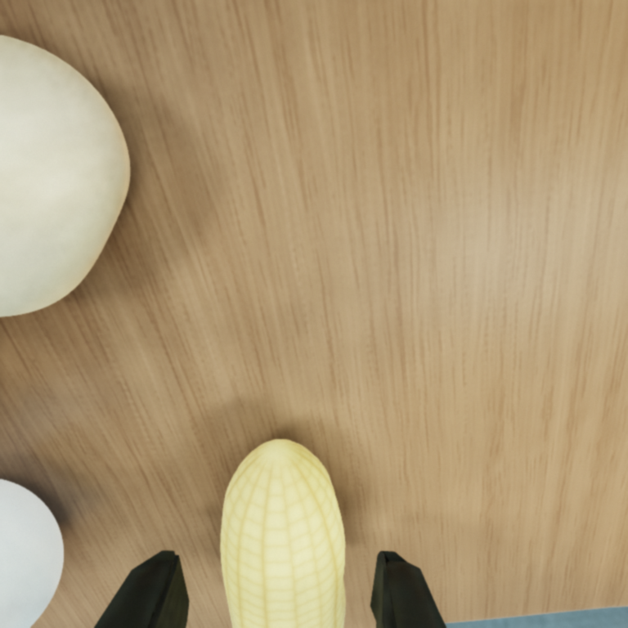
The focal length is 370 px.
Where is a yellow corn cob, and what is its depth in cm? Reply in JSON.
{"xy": [298, 538], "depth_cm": 8.0}
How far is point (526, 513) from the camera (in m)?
0.117
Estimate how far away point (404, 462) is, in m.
0.109
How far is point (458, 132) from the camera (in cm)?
7.4
